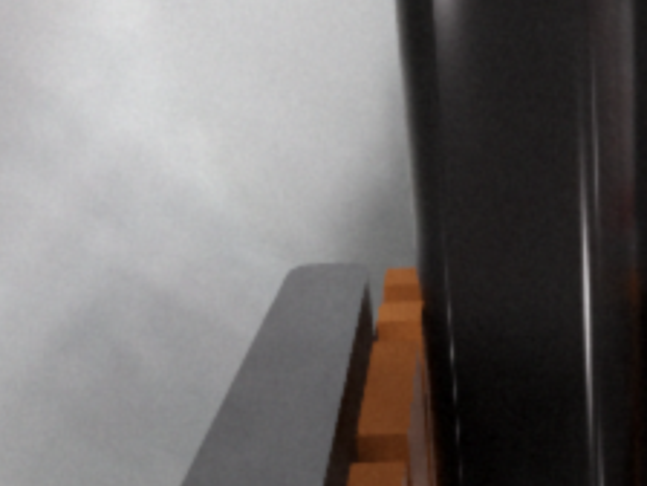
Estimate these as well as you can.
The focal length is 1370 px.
Quick check: how far is the surface at (582, 137) from the surface at (602, 4) in metres? -> My estimate is 0.006 meters.
Quick check: how far is the surface at (183, 88) from the surface at (212, 267) in metres? -> My estimate is 0.029 meters.
Quick check: how far is the surface at (203, 91) from the surface at (1, 18) in metres? -> My estimate is 0.030 meters.
Along the viewing direction, how far away is the surface at (212, 267) in metres? -> Approximately 0.221 meters.
Please determine whether the surface at (1, 18) is closer to the camera than the surface at (602, 4). -> no
I'm trying to tell which is farther from the camera, the surface at (183, 88) or the surface at (567, 322). -> The surface at (183, 88), by depth.
the depth at the surface at (582, 137) in metres? -> I'd say 0.059 meters.
